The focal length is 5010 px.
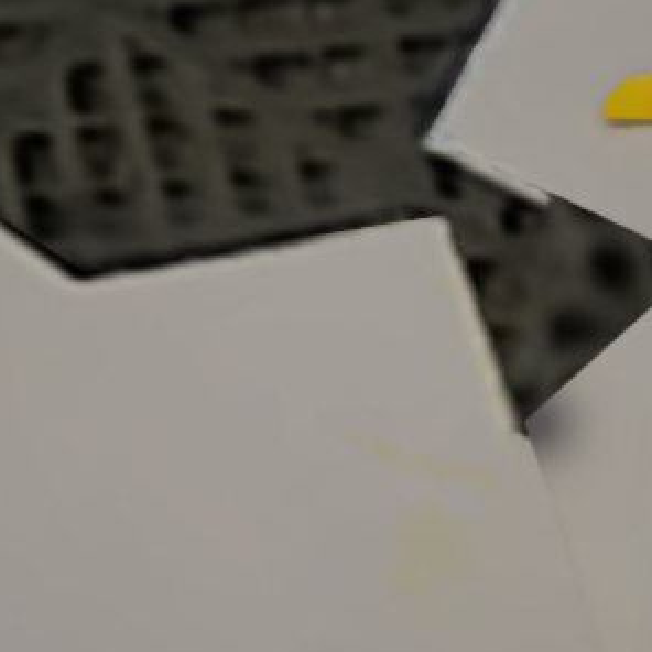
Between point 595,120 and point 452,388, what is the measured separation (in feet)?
0.53

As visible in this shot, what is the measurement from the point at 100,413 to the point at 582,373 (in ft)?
0.71

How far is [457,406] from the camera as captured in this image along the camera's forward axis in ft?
7.16

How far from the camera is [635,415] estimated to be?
2.20 metres

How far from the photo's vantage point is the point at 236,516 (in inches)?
84.15

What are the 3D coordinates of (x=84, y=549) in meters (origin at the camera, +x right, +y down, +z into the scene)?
(-0.102, 0.094, 2.119)

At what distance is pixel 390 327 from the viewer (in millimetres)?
2196

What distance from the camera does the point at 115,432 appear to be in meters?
2.15

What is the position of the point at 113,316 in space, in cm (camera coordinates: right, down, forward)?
(-9.2, -0.4, 217.6)

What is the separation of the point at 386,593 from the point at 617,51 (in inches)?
11.97

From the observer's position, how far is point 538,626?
2.14m

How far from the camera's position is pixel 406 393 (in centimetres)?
218.1

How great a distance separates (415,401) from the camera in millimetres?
2180

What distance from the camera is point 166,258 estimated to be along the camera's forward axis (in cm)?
219.6

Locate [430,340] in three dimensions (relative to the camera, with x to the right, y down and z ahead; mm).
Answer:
(46, 6, 2196)

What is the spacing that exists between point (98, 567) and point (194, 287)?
145 mm

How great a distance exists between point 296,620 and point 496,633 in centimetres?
8.6
